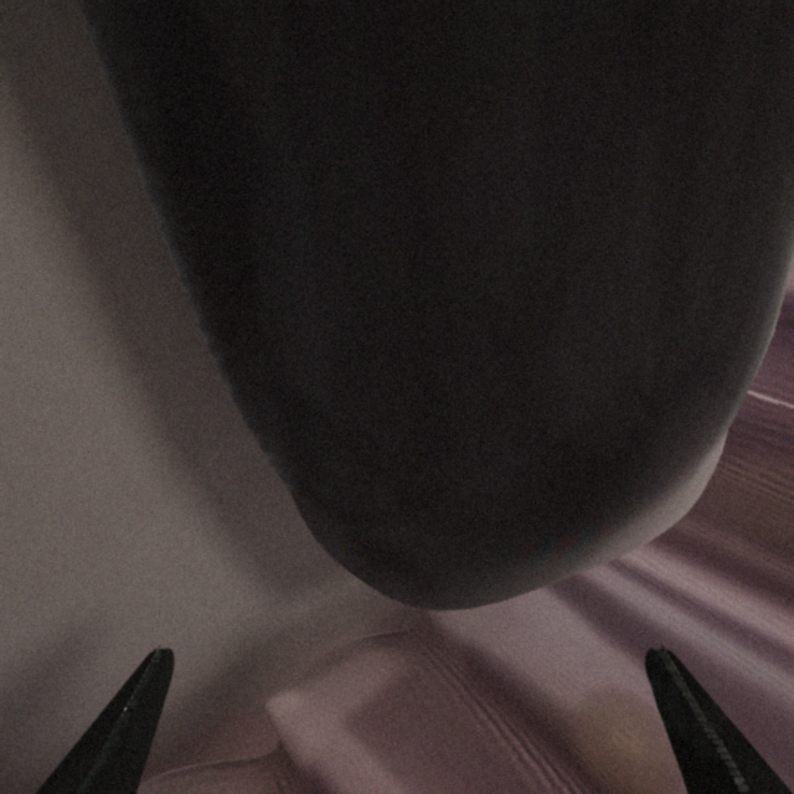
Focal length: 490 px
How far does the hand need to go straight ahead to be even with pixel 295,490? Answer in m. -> 0.052 metres.
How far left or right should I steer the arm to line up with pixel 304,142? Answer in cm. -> Left 1.7 centimetres.
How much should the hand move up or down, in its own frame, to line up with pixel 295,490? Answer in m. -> Down 0.013 metres.
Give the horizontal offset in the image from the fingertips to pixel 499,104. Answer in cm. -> Right 1.3 centimetres.
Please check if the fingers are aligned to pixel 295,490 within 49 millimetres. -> Yes.
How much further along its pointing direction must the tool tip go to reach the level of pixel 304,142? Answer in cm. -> 1.9 centimetres.
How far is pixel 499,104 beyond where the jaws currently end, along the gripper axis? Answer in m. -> 0.013 metres.
